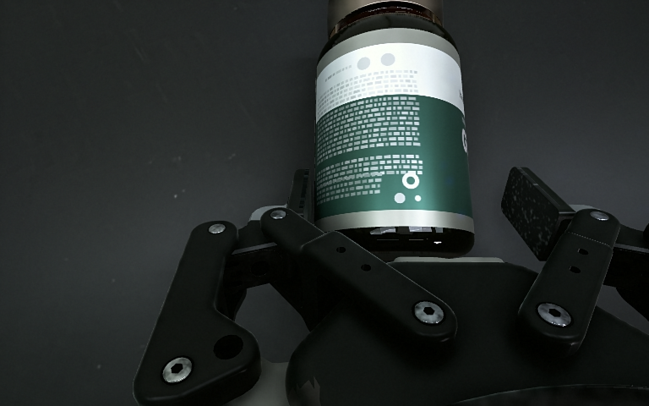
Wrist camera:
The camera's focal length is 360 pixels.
Seen from the camera, the spot at (89, 157) lies at a depth of 7.6 inches.
Seen from the camera, the spot at (41, 347) lies at a depth of 6.8 inches.
Seen from the camera, the spot at (193, 303) lies at a depth of 3.3 inches.
Seen from the camera, the spot at (228, 307) lies at a depth of 4.4 inches.
